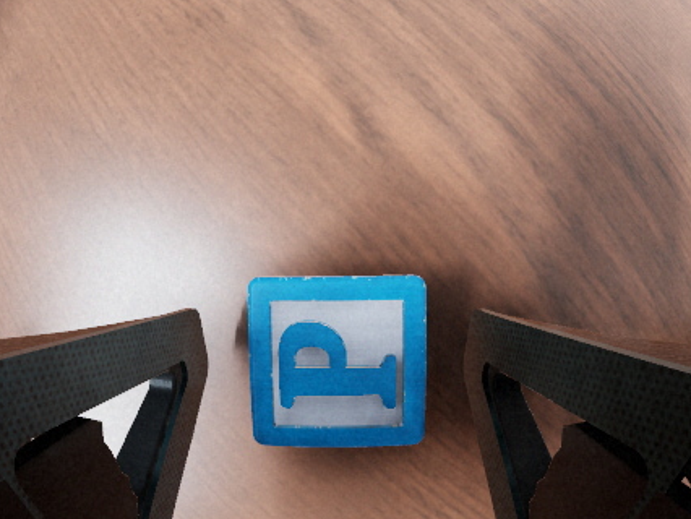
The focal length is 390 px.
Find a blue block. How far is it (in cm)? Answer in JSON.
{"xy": [367, 388], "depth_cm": 6.2}
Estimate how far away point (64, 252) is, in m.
0.10
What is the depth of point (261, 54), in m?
0.10
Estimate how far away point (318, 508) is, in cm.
8.8
